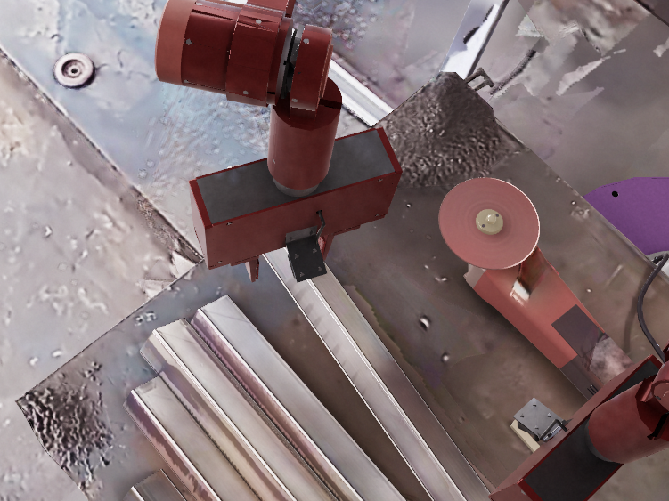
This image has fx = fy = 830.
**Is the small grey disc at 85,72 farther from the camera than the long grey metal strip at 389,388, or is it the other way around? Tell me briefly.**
Looks like the small grey disc.

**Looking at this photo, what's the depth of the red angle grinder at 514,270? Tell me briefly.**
Around 35.1 inches.

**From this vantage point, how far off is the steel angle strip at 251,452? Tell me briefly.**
Maybe 32.4 inches.

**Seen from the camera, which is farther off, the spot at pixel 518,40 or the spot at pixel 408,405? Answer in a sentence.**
It would be the spot at pixel 518,40.

